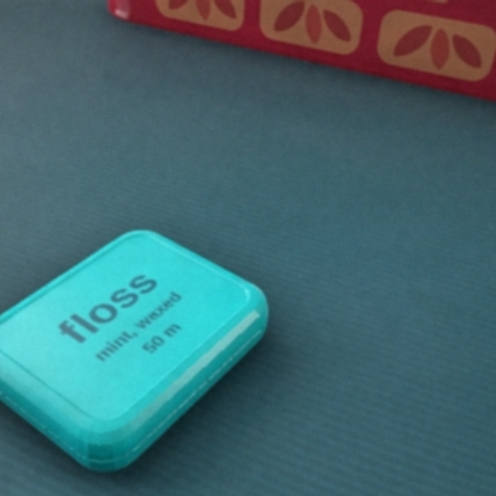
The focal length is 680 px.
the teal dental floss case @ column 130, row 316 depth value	13.7 cm
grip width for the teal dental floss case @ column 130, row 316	5.1 cm
